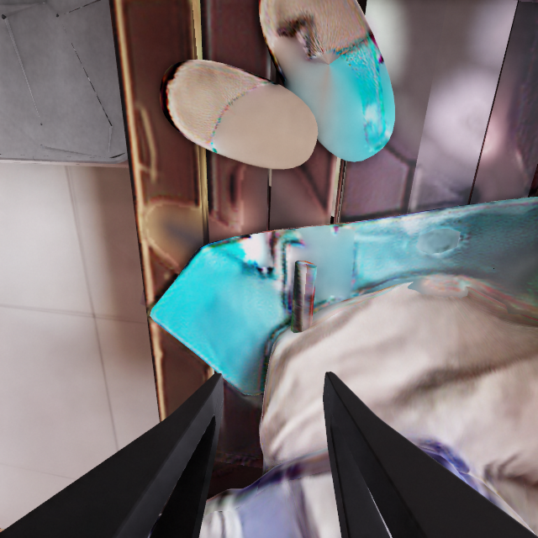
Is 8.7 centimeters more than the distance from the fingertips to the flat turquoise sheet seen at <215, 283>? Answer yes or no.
No.
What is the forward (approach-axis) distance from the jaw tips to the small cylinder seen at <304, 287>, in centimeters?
11.7
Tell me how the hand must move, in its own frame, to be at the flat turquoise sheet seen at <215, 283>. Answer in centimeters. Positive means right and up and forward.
-5.3, -1.8, 13.5
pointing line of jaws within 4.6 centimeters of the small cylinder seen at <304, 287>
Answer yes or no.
Yes.
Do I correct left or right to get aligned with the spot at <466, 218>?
right
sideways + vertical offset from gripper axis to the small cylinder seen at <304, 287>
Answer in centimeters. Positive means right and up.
2.3, -1.1
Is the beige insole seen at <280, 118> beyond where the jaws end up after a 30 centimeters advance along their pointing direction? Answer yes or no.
No.
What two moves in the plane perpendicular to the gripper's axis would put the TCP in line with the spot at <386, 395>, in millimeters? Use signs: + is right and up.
86, -87
